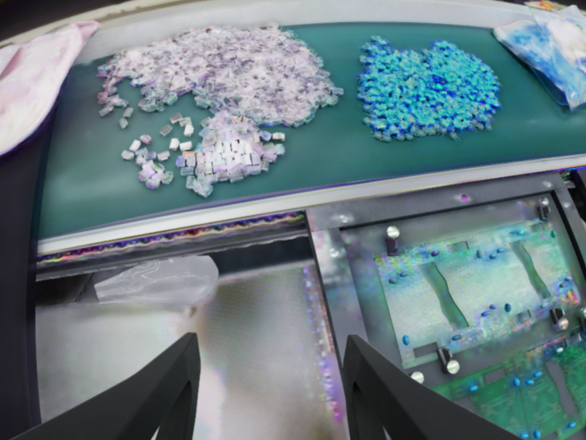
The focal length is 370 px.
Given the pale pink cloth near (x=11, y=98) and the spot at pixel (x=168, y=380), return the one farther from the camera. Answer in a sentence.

The pale pink cloth near (x=11, y=98) is further away.

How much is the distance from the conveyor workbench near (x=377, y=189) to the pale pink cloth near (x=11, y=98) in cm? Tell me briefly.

Around 31.2 centimeters.

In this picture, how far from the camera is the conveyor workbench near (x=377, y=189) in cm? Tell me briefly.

27.6 centimeters, roughly.

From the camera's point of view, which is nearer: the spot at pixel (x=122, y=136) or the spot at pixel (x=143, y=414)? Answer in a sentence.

The spot at pixel (x=143, y=414) is nearer.

